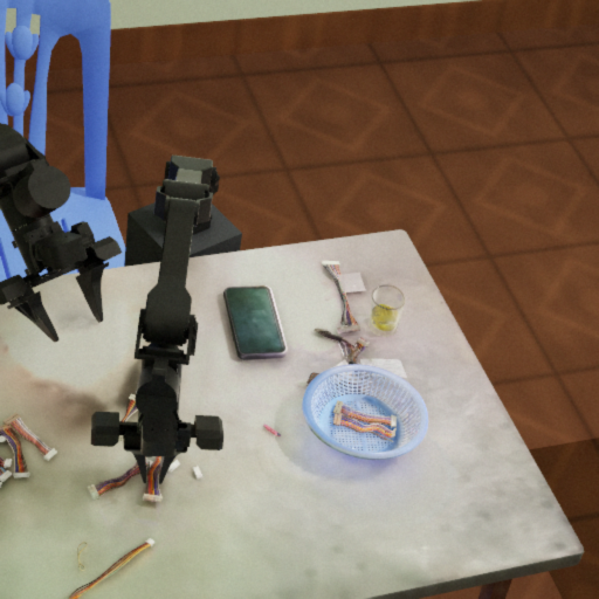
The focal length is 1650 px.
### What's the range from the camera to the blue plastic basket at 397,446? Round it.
roughly 8 feet

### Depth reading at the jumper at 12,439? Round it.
roughly 8 feet

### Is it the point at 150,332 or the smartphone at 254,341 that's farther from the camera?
the smartphone at 254,341

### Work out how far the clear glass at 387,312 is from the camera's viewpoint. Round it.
roughly 9 feet

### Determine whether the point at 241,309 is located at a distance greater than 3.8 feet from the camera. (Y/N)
Y

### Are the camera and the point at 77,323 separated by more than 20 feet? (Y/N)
N

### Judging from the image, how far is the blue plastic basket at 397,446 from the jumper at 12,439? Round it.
roughly 2 feet

